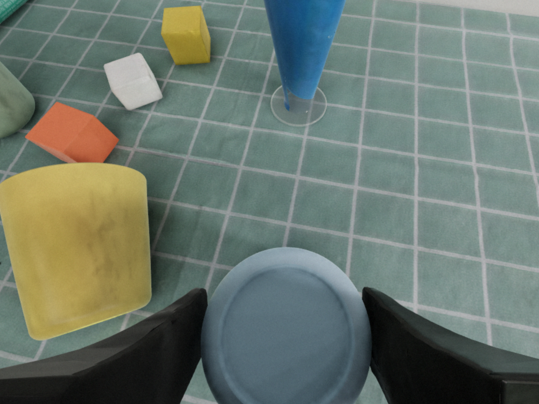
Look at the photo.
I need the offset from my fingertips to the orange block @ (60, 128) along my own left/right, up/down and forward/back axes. Go 6.5 inches left, 3.3 inches up and 3.7 inches forward.
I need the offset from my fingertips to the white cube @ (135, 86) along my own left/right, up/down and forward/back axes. Go 5.0 inches left, 4.9 inches up and 5.0 inches forward.
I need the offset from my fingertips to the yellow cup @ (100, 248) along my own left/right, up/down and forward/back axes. Go 3.9 inches left, 0.6 inches up and 1.3 inches forward.
